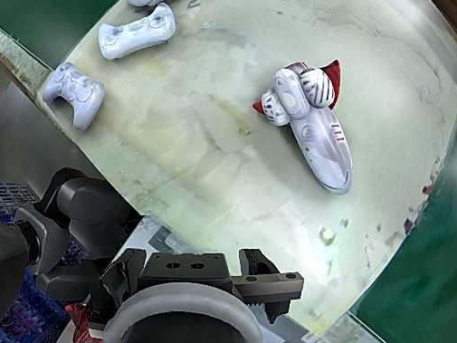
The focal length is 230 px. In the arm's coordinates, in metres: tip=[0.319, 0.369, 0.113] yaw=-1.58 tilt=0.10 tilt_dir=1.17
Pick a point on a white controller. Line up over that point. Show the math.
White controller: at (133, 33)
Going straight down, the gripper lands at: (202, 226)
Offset right in the picture ~ -0.088 m
Offset up in the picture ~ 0.252 m
Picture right, in the arm's axes = (cos(yaw), sin(yaw)) = (cos(-1.58), sin(-1.58)) = (-0.009, -1.000)
Picture up, in the arm's axes = (-sin(yaw), cos(yaw)) = (1.000, -0.009)
Move = offset right * picture right + offset up * picture up = -0.088 * (-0.009, -1.000) + 0.252 * (1.000, -0.009) = (0.253, 0.086) m
New position = tip + move = (0.319, 0.369) + (0.253, 0.086) = (0.572, 0.455) m
Length of the move = sqrt(0.253**2 + 0.086**2) = 0.267 m
Lined up to begin with (within 0.02 m)? 0.267 >= 0.02, so no
